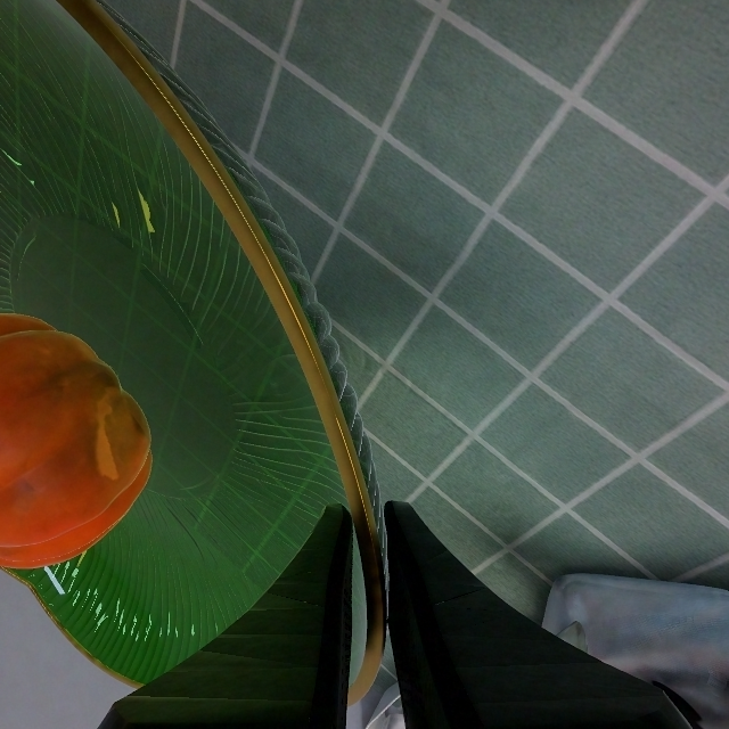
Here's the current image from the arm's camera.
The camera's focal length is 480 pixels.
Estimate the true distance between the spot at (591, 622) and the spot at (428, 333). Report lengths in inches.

5.4 in

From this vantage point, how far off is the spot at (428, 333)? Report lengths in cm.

19.4 cm

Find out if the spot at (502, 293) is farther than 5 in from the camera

yes

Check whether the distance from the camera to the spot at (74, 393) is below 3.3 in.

no

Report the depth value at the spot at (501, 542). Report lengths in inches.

8.8 in

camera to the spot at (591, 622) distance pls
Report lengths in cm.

19.8 cm

